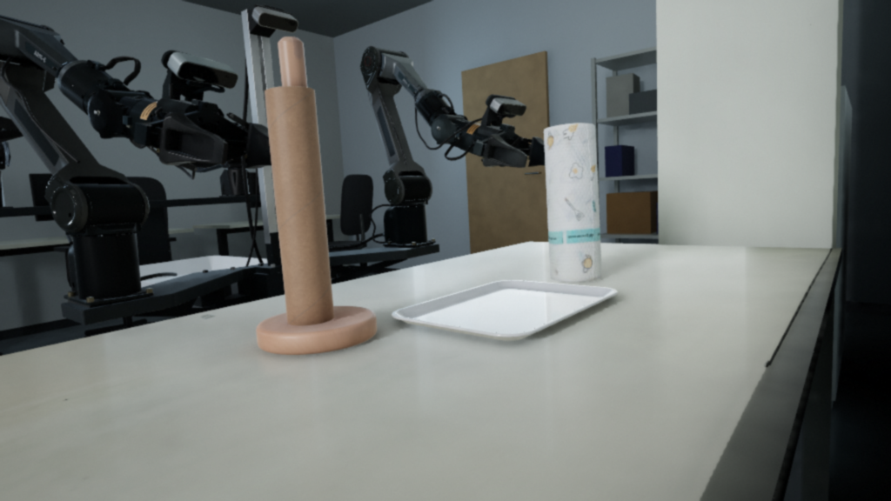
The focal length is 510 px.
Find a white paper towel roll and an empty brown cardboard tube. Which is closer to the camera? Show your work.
White paper towel roll: pixel (564, 165), depth ≈ 80.1 cm
Empty brown cardboard tube: pixel (303, 224), depth ≈ 52.5 cm
Comparison: 52.5 < 80.1
Closer to the camera: empty brown cardboard tube
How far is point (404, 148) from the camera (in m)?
1.139
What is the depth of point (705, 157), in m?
1.144
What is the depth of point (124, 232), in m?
0.675
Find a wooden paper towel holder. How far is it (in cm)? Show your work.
Location: (340, 330)
Endpoints: (256, 338), (376, 323)
Apparent size = √((376 - 256)² + (338 - 323)²) = 121 px
Actual size ≈ 12.4 cm
Depth = focal length × actual size / apparent size = 510 × 12.4 / 121 = 52.3 cm
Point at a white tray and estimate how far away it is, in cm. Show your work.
Location: (541, 303)
Endpoints: (396, 310), (583, 310)
Apparent size = 583 - 396 = 187 px
Actual size ≈ 22.4 cm
Depth = focal length × actual size / apparent size = 510 × 22.4 / 187 = 61.1 cm
